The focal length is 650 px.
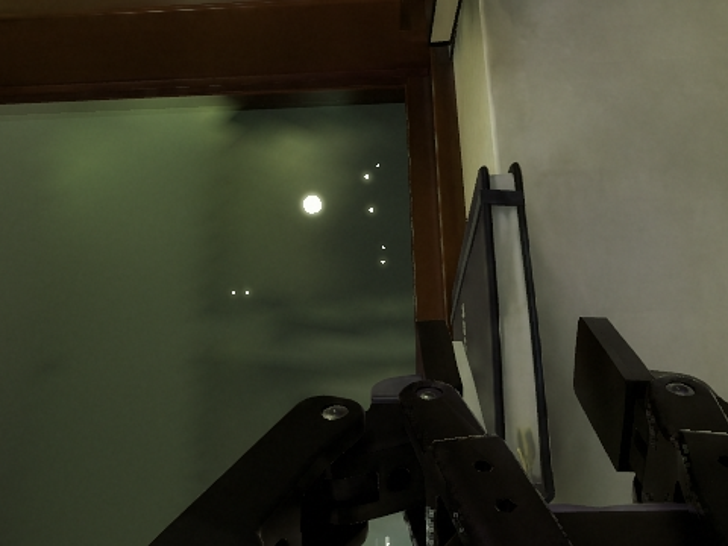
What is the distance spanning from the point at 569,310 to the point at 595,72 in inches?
5.51

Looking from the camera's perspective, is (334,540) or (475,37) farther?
(475,37)

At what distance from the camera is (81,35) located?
54.4cm

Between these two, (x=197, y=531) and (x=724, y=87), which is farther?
(x=724, y=87)

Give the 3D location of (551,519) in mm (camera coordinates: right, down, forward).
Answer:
(24, 32, 82)

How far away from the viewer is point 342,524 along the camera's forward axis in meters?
0.119

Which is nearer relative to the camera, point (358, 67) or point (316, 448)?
point (316, 448)

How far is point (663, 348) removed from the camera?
12.32 inches

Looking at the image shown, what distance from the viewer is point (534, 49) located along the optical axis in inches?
14.50

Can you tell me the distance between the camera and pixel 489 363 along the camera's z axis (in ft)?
0.864

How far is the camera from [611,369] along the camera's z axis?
0.457 feet

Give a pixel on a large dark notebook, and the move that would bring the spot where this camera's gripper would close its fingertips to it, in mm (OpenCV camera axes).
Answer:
(505,281), offset (20, -17, 92)

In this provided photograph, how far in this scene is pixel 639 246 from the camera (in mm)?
329

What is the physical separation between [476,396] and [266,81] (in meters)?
0.402

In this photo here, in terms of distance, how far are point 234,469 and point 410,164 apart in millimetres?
486

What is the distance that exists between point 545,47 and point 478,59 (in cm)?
4.2

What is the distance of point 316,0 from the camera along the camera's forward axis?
0.512 m

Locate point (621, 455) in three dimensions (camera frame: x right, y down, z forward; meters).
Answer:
(0.054, 0.038, 0.134)
